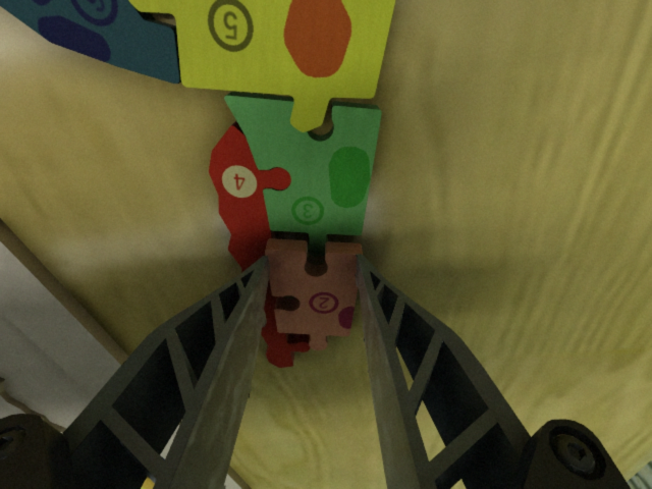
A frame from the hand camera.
Tell me the distance from the viewpoint to the point at x=80, y=269.
Answer: It's about 12.2 cm away.
What's the length of the vector from the point at x=273, y=359 to the point at x=167, y=118?
Answer: About 10.6 cm apart.
What's the distance from my viewpoint to the point at x=41, y=379?
Answer: About 16.1 cm from the camera.
Which sits closer to the camera, the point at x=445, y=6 or the point at x=474, y=326, in this frame?
Answer: The point at x=445, y=6 is nearer the lens.
Could you figure out which of the point at x=167, y=118 and the point at x=273, y=359 is farther away?
Answer: That would be the point at x=273, y=359.
Give the depth of the point at x=175, y=284 relative to the camera.
Answer: Looks like 12.7 cm.
I'd like to know the distance between the point at x=175, y=284 and the point at x=80, y=269.
Answer: About 3.6 cm.
The point at x=445, y=6 from the point at x=41, y=379, distance?
Answer: ~23.2 cm
